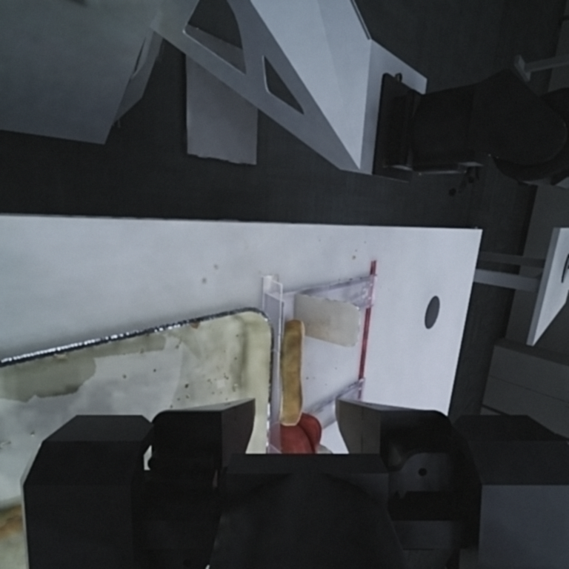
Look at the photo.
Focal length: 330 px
> From where this photo was taken, how far away is point (44,313)?
(A) 82 millimetres (B) 356 millimetres (C) 171 millimetres (D) 739 millimetres
(C) 171 millimetres
> From where this photo was taken, how far away is the red slice located at (315,431)?
(A) 284 millimetres (B) 457 millimetres
(A) 284 millimetres
> From where this photo was taken, how far away is the brown bun located at (287,416)?
(A) 244 millimetres (B) 455 millimetres
(A) 244 millimetres
> From where this photo was taken, how far away is point (241,358)?
(A) 818 millimetres (B) 157 millimetres (C) 273 millimetres (D) 472 millimetres
(C) 273 millimetres
> From where this photo was taken, how far away is point (159,290)?
(A) 213 millimetres (B) 114 millimetres
(A) 213 millimetres
> From where this photo was taken, how far away is point (361,187)?
(A) 1642 millimetres (B) 867 millimetres
(A) 1642 millimetres
